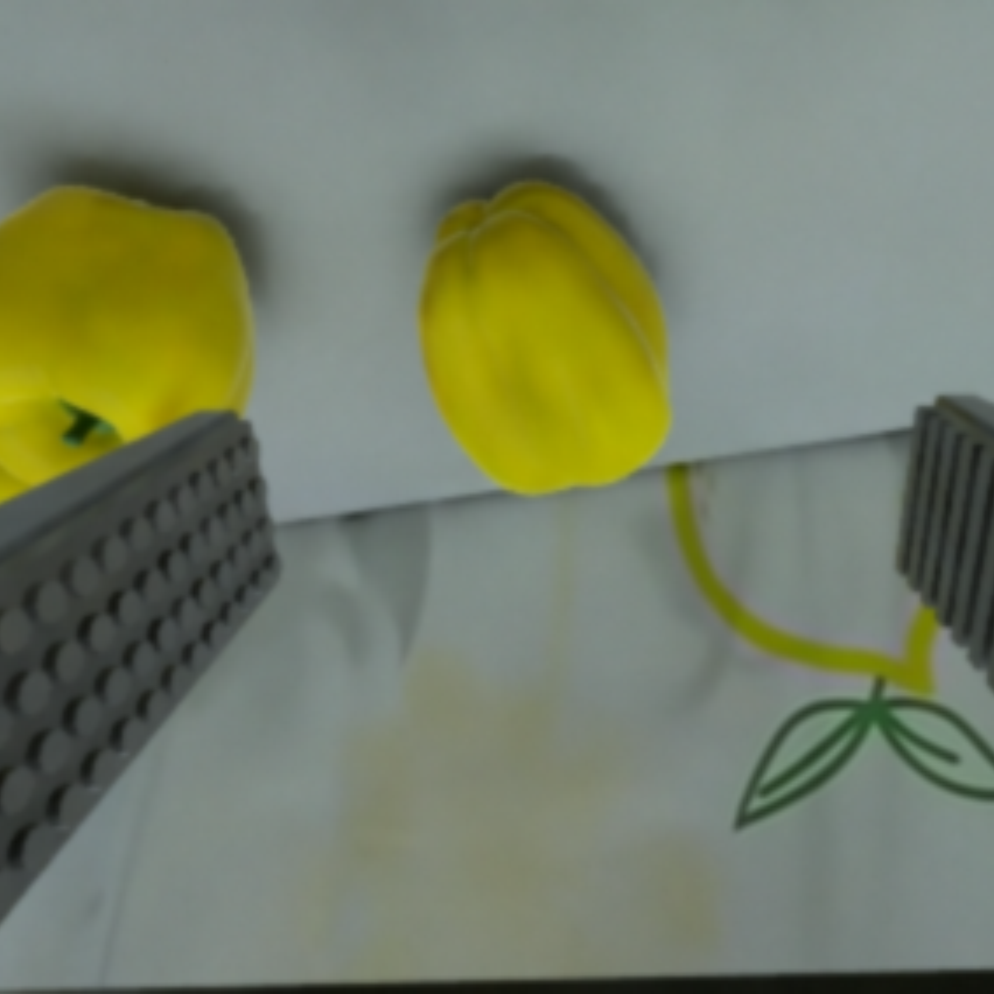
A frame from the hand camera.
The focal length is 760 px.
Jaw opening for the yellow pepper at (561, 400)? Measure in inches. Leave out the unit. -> 3
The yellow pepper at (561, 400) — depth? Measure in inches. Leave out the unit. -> 8
